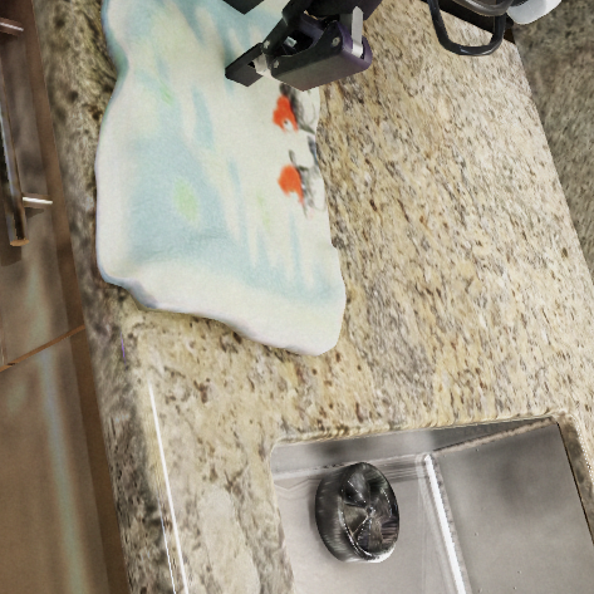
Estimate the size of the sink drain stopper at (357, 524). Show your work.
Real span ≈ 8.0 cm
Edges: (357, 463), (357, 562)
Span in pixels = 562 - 463 = 99 px
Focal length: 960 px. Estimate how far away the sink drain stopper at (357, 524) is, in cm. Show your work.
Distance = focal length * real span / span in pixels = 960 * 8.0 / 99 = 77.6 cm
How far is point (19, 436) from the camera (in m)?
0.624
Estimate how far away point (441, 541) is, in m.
0.897
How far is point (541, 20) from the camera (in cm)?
100.3
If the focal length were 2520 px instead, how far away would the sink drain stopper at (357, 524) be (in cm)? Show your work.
Distance = focal length * real span / span in pixels = 2520 * 8.0 / 99 = 203.6 cm
